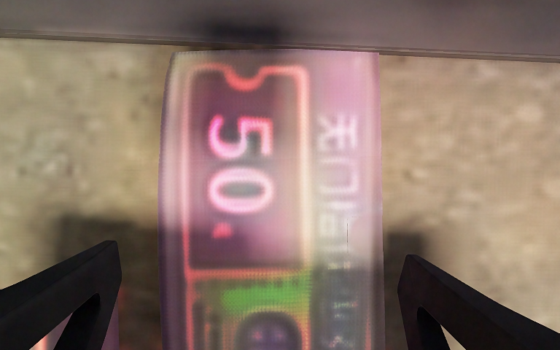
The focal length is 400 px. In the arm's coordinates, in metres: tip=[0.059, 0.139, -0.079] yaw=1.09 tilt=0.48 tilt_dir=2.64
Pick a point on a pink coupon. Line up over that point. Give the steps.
Pink coupon: pixel (265, 144)
Spot straight below the gripper: (262, 254)
Gap right in the image ~ -0.001 m
Gap up in the image ~ 0.036 m
Image right, in the arm's axes = (cos(yaw), sin(yaw)) = (cos(1.09), sin(1.09)) = (0.462, 0.887)
Image up, in the arm's axes = (-sin(yaw), cos(yaw)) = (-0.887, 0.462)
Move = gap right * image right + gap up * image up = -0.001 * (0.462, 0.887) + 0.036 * (-0.887, 0.462) = (-0.032, 0.016) m
Target = tip + move = (0.059, 0.139) + (-0.032, 0.016) = (0.027, 0.155) m
Length of the move = sqrt((-0.032)**2 + 0.016**2) = 0.036 m
Lined up to begin with (within 0.02 m)? 0.036 >= 0.02, so no
